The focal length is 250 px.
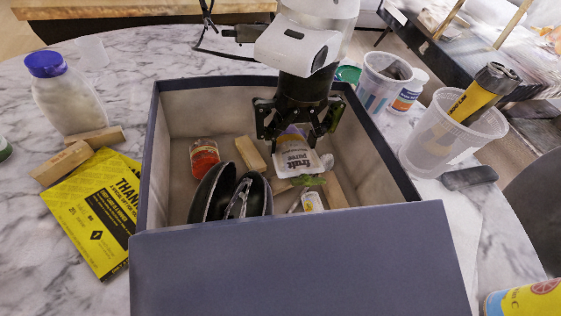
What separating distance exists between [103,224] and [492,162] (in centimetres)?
215.0

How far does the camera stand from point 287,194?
40.0 cm

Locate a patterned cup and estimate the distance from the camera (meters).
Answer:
(379, 96), 0.475 meters

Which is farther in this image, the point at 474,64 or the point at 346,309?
the point at 474,64

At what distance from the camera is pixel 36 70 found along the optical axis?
302 millimetres

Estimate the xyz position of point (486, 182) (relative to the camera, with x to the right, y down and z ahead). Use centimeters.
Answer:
(39.6, 4.6, 47.4)

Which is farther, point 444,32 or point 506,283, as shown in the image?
point 444,32

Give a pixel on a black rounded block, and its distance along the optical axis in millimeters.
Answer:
(468, 175), 472 millimeters

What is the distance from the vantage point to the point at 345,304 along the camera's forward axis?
8.75 inches

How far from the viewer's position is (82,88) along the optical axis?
34.1 centimetres

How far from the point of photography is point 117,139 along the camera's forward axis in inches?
15.92

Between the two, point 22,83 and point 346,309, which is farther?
point 22,83

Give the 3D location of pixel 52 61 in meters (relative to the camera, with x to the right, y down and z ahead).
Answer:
(-0.286, -0.120, 0.309)

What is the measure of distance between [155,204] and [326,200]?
0.826 ft

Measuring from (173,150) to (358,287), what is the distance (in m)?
0.340

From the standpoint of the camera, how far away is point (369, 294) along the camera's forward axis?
0.752 ft

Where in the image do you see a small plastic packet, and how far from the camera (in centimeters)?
[299, 158], 39.7 centimeters

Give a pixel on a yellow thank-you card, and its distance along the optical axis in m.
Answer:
(103, 188), 0.350 m

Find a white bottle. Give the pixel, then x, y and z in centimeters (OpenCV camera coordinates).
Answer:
(65, 94), at (-29.1, -8.6, 33.3)

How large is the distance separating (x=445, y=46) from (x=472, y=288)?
6.057 ft

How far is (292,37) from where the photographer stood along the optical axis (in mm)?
247

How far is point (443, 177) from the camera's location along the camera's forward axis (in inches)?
18.43

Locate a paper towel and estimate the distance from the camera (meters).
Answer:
(472,301), 0.347 meters
